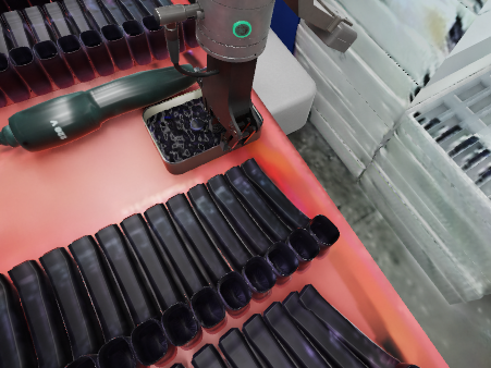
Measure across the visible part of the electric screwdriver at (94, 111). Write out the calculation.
Actual size ≈ 4.6 cm
Endpoints: (87, 89), (100, 127)
Size in the image = √((100 − 87)² + (127 − 89)²) = 40 px
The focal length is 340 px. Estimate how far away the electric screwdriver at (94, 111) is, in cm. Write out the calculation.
Depth = focal length × actual size ÷ size in the image = 340 × 4.6 ÷ 40 = 39.1 cm
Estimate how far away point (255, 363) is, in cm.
30.9
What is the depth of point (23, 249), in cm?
34.5
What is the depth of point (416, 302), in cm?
110.4
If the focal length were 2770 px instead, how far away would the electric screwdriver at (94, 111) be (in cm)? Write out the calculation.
Depth = focal length × actual size ÷ size in the image = 2770 × 4.6 ÷ 40 = 318.5 cm
